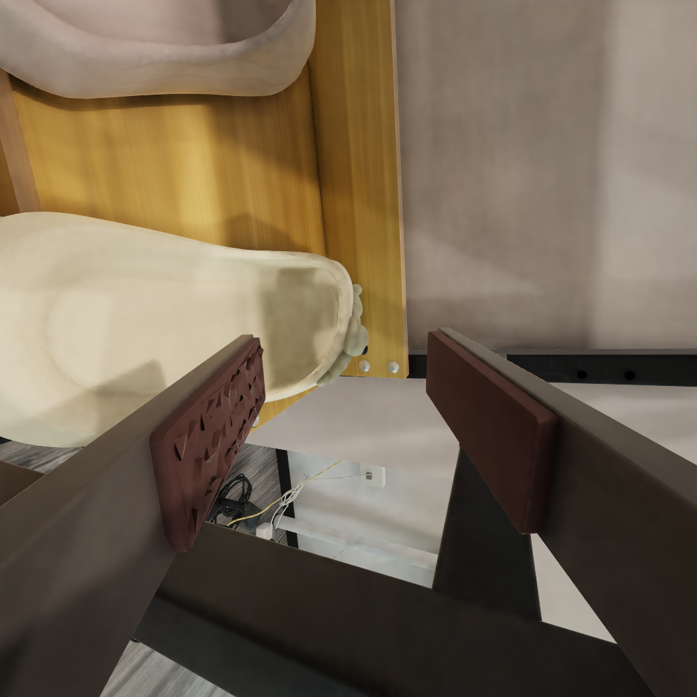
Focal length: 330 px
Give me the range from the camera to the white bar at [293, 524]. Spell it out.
one hundred thirty-four centimetres

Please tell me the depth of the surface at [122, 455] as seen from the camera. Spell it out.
four centimetres

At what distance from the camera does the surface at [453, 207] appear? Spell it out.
thirty-two centimetres

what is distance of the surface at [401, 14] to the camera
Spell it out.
thirty-one centimetres

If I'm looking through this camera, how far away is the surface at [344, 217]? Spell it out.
thirty-one centimetres

